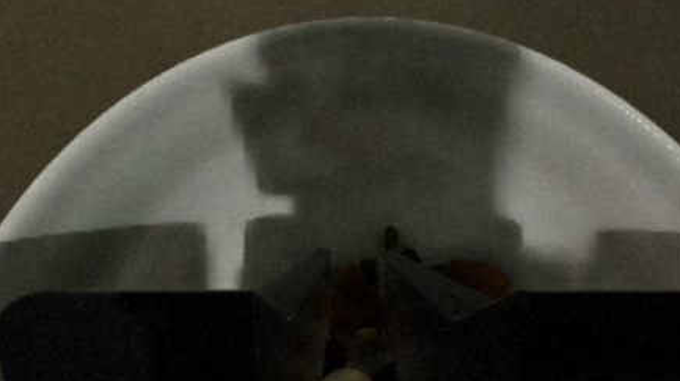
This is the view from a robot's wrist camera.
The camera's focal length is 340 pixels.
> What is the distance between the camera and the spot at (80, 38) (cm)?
16.9
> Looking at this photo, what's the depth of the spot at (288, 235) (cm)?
11.8
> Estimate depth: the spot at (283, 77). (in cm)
9.0
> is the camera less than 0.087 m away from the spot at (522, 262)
No.
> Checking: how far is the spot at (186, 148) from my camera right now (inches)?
3.5
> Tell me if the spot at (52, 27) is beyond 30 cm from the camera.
No.
